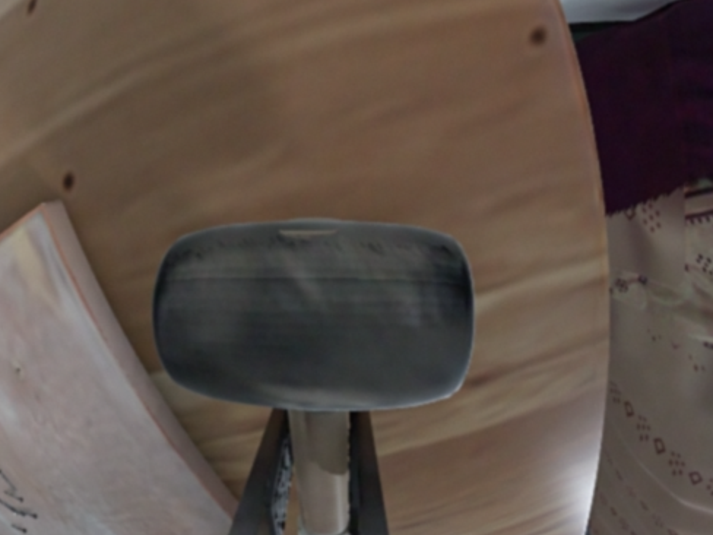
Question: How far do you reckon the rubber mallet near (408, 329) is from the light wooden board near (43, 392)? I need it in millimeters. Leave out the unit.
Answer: 207

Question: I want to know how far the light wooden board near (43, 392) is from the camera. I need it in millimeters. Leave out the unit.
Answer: 166

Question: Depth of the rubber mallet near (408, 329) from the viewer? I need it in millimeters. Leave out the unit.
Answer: 88

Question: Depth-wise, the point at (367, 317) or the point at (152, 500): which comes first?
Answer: point at (367, 317)

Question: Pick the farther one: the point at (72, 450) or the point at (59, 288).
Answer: point at (72, 450)

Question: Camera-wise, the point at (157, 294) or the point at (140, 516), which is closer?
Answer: point at (157, 294)

